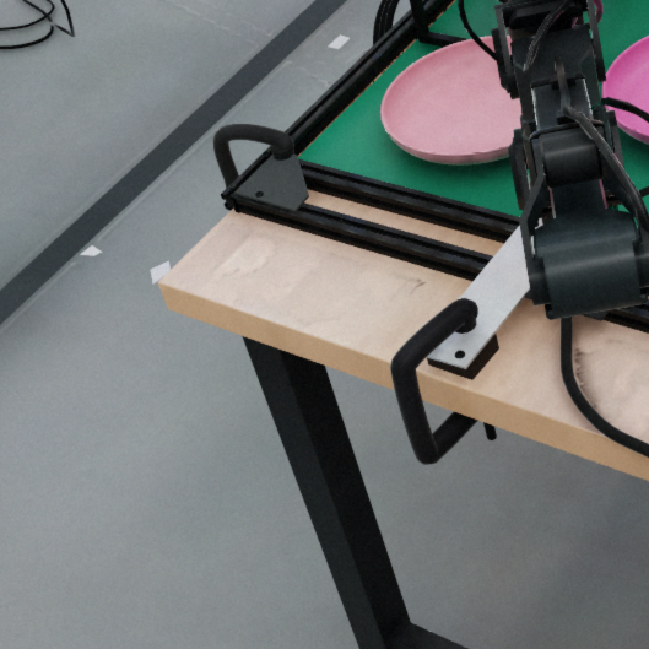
Camera distance of the surface at <334, 412>?
=> around 1.68 m
How far back is the surface at <44, 441> relative to the surface at <239, 268>, as seen by the camera?
=> around 1.02 m
The surface at <245, 593> — depth?
=> around 2.23 m
What is the distance between the camera and the surface at <9, 416>?
=> around 2.62 m
Tell me the distance from the viewpoint to the surface at <220, 540>.
=> around 2.31 m
